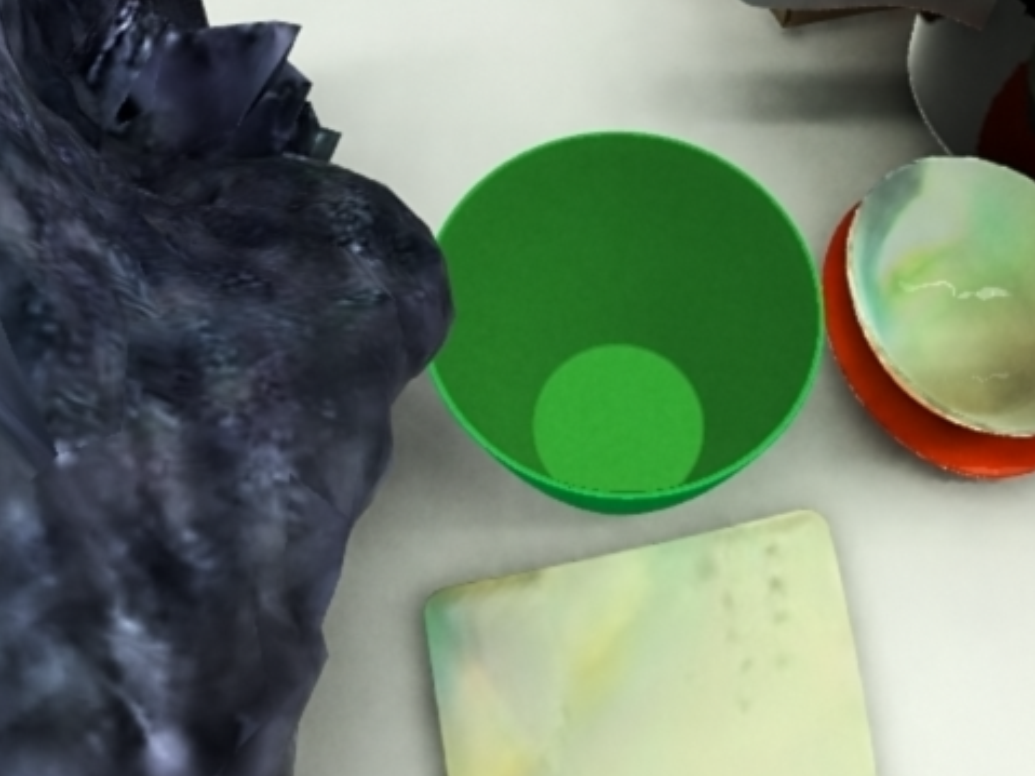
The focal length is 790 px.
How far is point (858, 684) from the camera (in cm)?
17.8
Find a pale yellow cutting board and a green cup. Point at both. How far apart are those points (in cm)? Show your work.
Pale yellow cutting board: pixel (651, 746), depth ~ 18.5 cm
Green cup: pixel (647, 282), depth ~ 19.4 cm
Gap in the image plane ~ 11.7 cm
Depth gap = 19.4 - 18.5 = 0.9 cm
Distance = sqrt(gap in the image plane**2 + depth gap**2) = sqrt(11.7**2 + 0.9**2) = 11.7 cm
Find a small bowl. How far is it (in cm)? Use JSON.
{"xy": [979, 292], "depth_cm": 19.8}
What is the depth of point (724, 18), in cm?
25.2
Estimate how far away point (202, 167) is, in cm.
12.8
